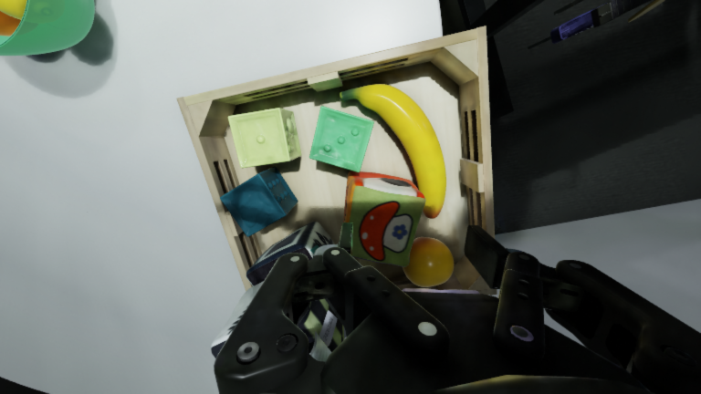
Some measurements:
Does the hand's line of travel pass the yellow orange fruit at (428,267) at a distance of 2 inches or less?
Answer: No
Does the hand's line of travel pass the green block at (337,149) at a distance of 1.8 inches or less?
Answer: No
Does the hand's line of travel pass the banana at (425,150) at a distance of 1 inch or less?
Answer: No
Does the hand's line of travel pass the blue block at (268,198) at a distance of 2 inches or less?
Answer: No
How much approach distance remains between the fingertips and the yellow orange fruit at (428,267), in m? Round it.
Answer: 0.09 metres
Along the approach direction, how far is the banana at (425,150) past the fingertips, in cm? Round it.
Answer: 11 centimetres
